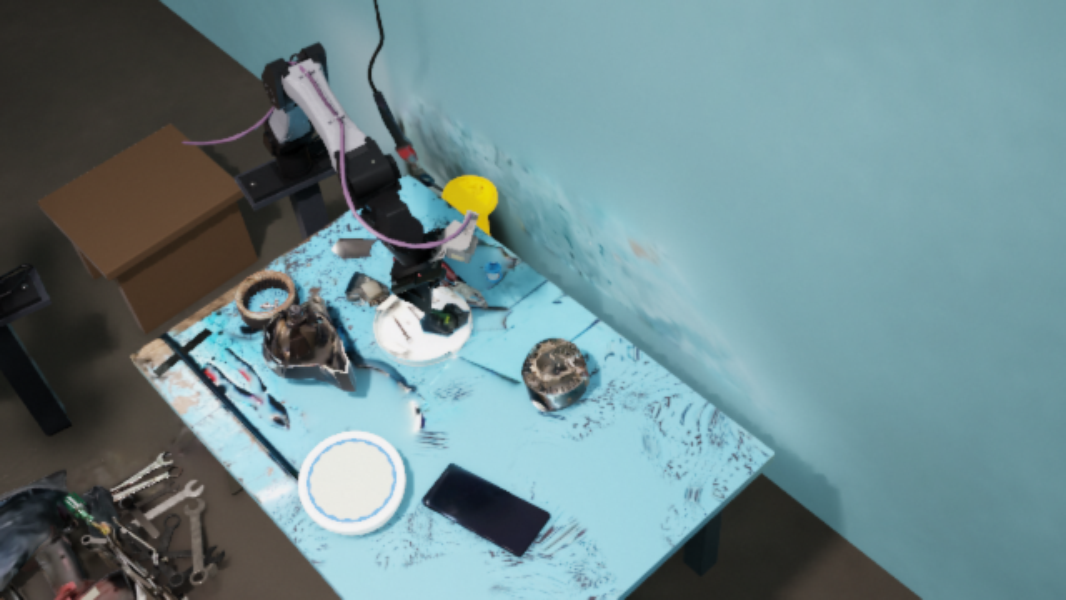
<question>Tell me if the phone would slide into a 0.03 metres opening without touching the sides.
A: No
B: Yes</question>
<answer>A: No</answer>
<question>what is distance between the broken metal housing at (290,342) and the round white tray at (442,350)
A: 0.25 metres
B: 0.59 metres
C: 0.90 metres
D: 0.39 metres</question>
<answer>A: 0.25 metres</answer>
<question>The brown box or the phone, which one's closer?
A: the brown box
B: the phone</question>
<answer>B: the phone</answer>
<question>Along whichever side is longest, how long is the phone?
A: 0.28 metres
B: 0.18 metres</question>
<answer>B: 0.18 metres</answer>
